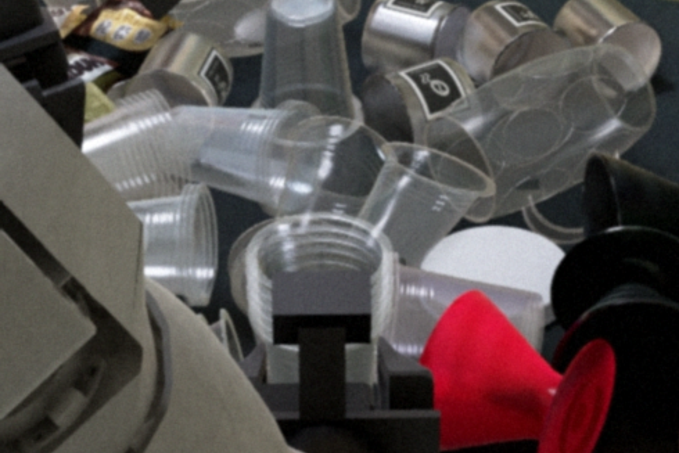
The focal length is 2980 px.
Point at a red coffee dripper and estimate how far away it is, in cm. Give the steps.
Position in the image: (500, 405)
Opposite edges: (421, 355), (601, 427)
Apparent size = √((601 - 421)² + (427 - 355)²) = 194 px
Physical size ≈ 10.4 cm
Distance = focal length × physical size / apparent size = 2980 × 10.4 / 194 = 159.8 cm
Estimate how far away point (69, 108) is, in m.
1.51
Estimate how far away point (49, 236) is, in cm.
80.1
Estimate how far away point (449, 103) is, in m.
1.74
